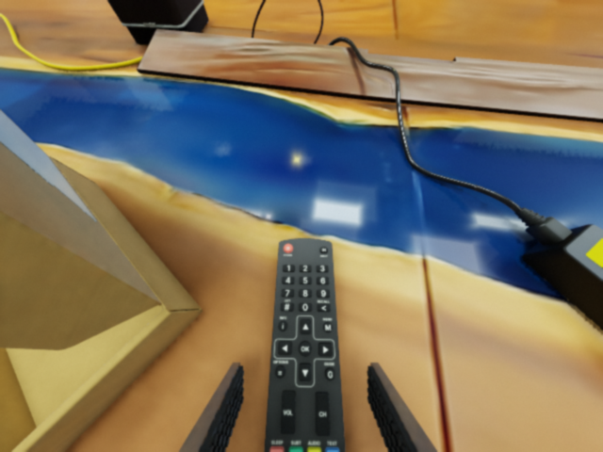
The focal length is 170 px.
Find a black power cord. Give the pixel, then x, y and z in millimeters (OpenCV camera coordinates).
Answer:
(505, 201), at (203, -25, 173)

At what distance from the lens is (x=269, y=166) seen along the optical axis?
8.55 inches

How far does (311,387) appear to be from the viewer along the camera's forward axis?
0.377 feet

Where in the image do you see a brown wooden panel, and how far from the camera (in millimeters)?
[250,65], 286 millimeters

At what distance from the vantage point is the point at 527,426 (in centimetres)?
12.2

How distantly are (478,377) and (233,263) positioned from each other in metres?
0.218

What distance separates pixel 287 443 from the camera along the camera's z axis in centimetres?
10.4

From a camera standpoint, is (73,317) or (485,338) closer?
(73,317)

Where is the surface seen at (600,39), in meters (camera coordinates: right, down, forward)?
(0.605, -0.378, 0.353)

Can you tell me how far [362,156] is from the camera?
22.4 centimetres

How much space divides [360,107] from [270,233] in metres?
0.237

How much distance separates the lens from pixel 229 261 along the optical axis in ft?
0.554

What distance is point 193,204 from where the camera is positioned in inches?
7.66

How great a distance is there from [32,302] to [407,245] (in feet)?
0.751

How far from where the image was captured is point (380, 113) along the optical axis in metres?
0.259

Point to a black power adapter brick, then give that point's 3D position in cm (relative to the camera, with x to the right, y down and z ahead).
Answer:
[561,254], at (21.2, 2.3, 14.2)

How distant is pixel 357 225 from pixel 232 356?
0.528 feet

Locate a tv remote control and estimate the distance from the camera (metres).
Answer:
[298, 297], 0.138 metres

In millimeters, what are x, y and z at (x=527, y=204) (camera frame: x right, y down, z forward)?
(252, -24, 195)

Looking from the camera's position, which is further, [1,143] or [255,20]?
[255,20]

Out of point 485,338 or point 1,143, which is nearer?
point 1,143
